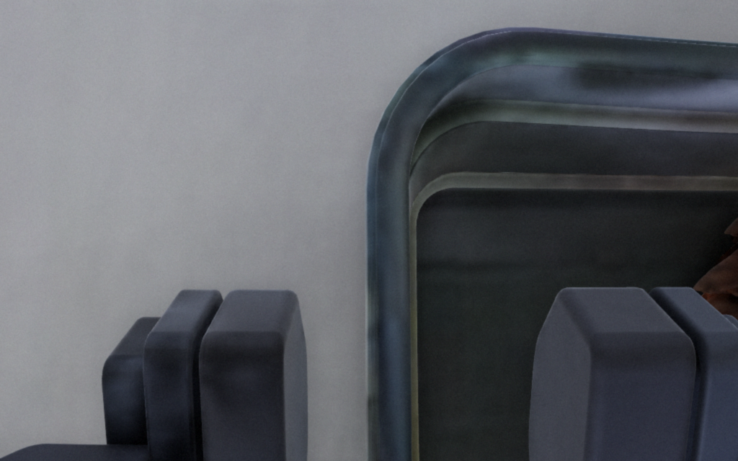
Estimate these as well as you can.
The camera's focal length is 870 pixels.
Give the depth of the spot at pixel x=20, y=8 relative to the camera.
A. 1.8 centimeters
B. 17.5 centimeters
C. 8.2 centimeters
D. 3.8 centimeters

B

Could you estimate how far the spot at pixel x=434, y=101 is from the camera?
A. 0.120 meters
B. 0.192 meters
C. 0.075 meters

A

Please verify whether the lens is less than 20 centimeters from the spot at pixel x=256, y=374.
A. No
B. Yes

B

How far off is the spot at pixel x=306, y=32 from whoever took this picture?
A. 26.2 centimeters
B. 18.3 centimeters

B

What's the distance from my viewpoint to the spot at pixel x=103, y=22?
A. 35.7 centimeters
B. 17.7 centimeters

B

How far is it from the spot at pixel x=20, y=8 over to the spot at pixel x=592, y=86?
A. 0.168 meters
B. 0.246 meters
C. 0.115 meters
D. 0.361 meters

C

